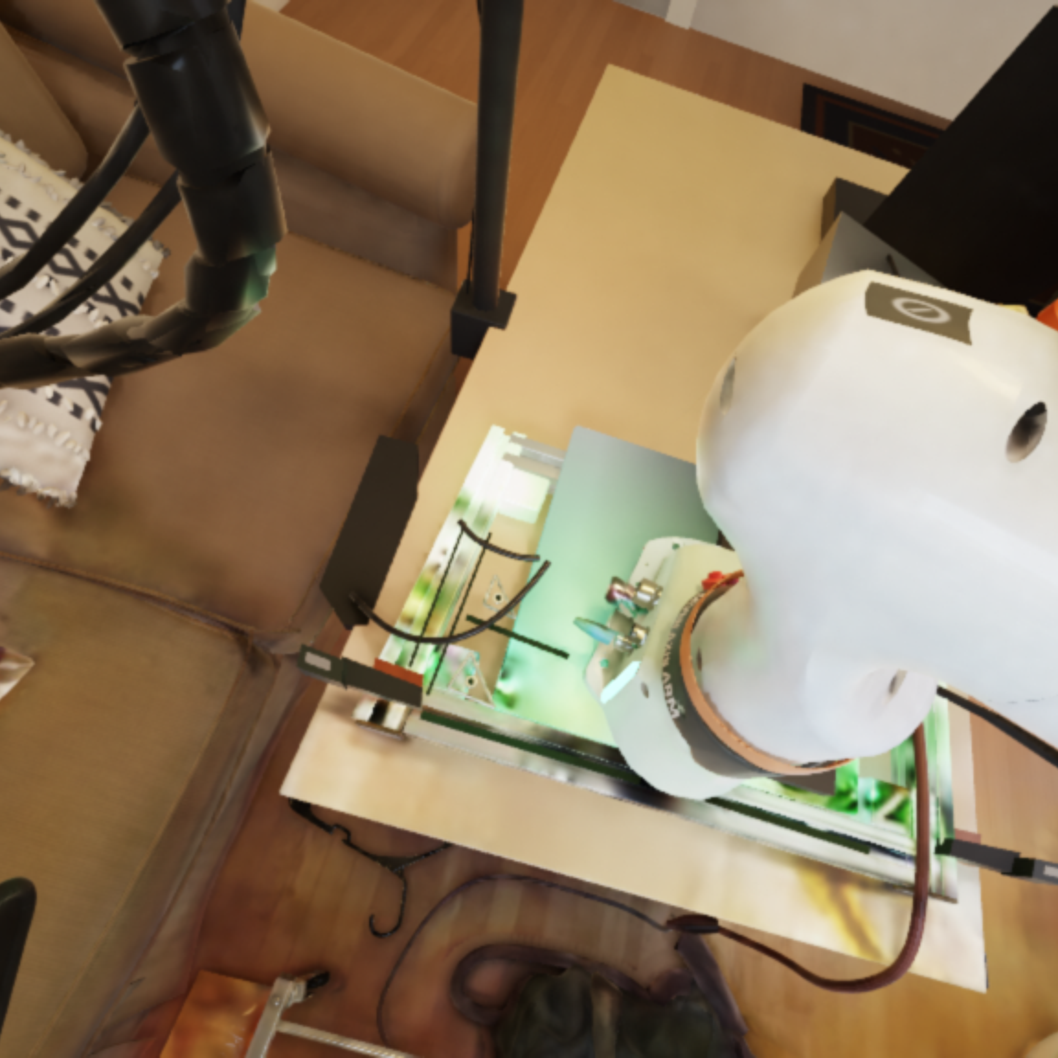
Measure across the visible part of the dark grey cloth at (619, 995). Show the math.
Physical size ≈ 50.9 cm
Edges: (450, 995), (732, 995)
Apparent size = 732 − 450 = 282 px
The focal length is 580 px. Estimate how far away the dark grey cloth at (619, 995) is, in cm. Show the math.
Distance = focal length × physical size ÷ apparent size = 580 × 50.9 ÷ 282 = 104.7 cm
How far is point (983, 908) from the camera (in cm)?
121.2
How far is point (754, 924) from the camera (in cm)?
48.2
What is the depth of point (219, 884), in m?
1.005
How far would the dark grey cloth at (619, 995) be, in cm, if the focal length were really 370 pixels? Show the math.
Distance = focal length × physical size ÷ apparent size = 370 × 50.9 ÷ 282 = 66.8 cm
